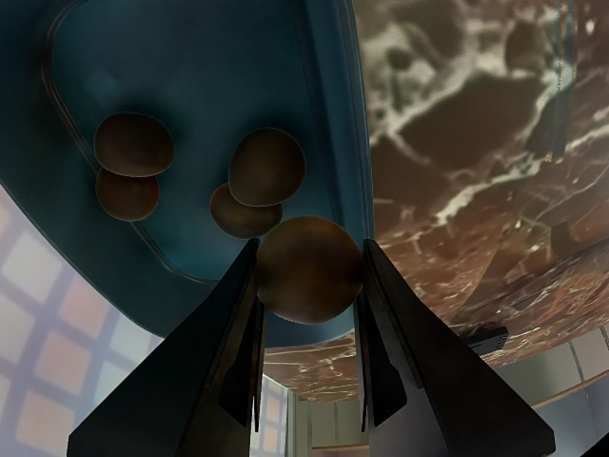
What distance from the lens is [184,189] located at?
6.80 inches

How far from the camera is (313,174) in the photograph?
0.17 m

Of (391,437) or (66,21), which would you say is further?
(66,21)

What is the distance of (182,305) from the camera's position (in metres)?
0.23

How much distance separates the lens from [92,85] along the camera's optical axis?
0.394ft

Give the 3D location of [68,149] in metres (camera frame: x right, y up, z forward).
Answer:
(-0.132, 0.044, 0.136)

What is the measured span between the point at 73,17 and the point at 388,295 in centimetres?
17.2

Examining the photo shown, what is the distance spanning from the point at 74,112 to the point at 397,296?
0.18 metres

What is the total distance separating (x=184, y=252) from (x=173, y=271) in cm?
2.6

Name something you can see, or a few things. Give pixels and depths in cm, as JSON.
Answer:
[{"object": "brown rounded fruit", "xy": [298, 279], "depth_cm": 8.4}]

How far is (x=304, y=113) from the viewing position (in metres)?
0.14

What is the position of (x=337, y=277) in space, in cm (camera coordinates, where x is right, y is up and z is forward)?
(0.9, -1.4, 8.6)

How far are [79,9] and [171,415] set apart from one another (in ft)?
0.53

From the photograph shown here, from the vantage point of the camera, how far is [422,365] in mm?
52

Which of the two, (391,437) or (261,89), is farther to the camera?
(261,89)

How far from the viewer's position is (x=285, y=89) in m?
0.13

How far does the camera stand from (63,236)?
13.5cm

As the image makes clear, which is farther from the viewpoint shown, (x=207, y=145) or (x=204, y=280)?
(x=204, y=280)
